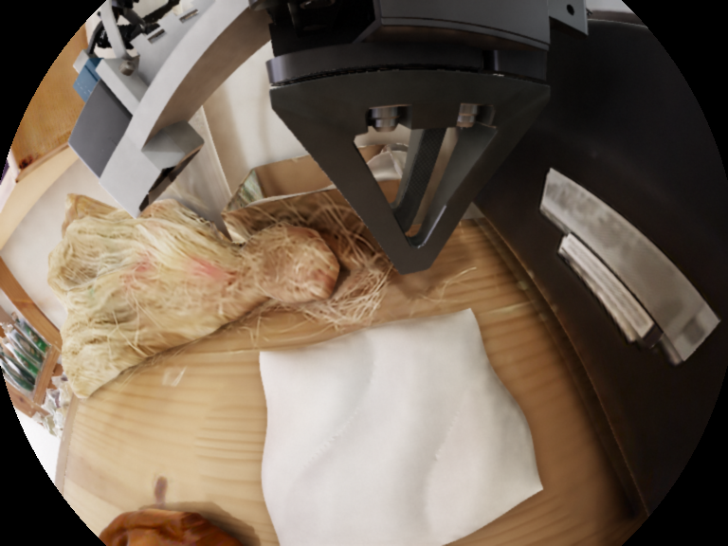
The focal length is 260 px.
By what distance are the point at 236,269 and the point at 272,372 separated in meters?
0.073

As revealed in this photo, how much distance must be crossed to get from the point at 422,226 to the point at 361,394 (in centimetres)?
9.4

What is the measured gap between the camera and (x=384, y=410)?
0.396 ft

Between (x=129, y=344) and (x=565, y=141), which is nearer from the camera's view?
(x=565, y=141)

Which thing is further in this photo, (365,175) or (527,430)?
(527,430)

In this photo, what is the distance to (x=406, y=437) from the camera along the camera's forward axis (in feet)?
0.355

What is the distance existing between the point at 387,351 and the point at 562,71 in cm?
18.3

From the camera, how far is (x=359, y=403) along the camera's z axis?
0.414 ft

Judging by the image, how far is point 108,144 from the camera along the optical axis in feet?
0.149

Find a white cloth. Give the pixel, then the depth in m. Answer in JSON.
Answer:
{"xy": [455, 437], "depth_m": 0.106}

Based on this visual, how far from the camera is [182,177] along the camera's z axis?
6.26 inches

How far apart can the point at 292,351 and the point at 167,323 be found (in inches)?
3.91

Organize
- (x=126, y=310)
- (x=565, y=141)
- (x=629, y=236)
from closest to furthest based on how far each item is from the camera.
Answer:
(x=629, y=236) < (x=565, y=141) < (x=126, y=310)

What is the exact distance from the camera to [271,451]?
10.9 cm

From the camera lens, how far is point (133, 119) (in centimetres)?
4.3

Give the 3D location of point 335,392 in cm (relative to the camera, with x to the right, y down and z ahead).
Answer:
(-1.6, 6.5, 13.0)

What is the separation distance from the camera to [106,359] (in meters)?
0.128

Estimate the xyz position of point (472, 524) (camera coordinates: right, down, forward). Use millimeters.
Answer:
(50, 117, 71)
